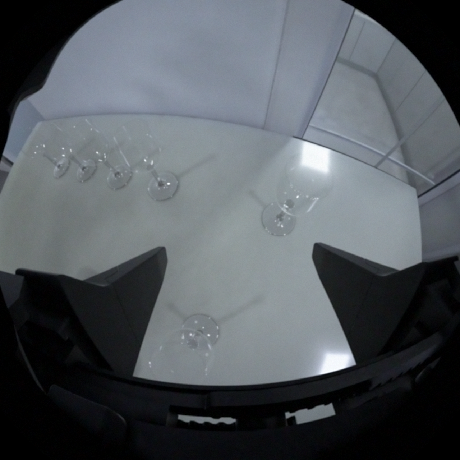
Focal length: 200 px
Query: The clear wine glass at (175, 359), left of the hand or right of it?
1: left
2: right
Result: 1
Query: how much do we translate the arm in the plane perpendicular to the gripper's axis to target the spot at pixel (138, 371)
1: 0.156 metres right and 0.253 metres up
2: 0.156 metres left and 0.253 metres down
3: 0.156 metres right and 0.253 metres down
4: 0.156 metres left and 0.253 metres up
Result: 2
Query: Need the vertical delta between the gripper's pointing axis and the clear wine glass at (175, 359) in tool coordinates.
1: 0.149 metres up
2: 0.149 metres down
Result: 2
Query: how much to nudge the hand left or right for the spot at pixel (218, 190)
1: 0.022 metres right
2: 0.022 metres left
Result: 2
Query: Distance, please: fingertips to the spot at pixel (384, 205).
1: 0.178 metres
2: 0.380 metres
Result: 2
